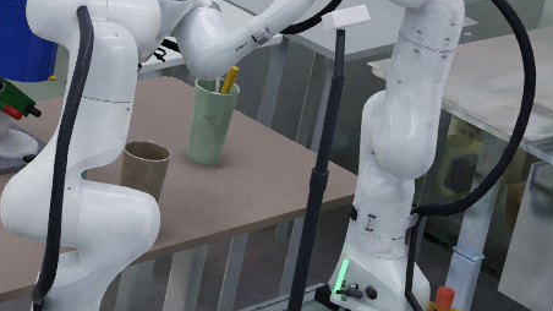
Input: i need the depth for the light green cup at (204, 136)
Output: 450 centimetres
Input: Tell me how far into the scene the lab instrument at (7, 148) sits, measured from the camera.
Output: 435 centimetres
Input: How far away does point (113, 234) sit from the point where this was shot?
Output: 361 centimetres
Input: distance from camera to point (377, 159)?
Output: 429 centimetres
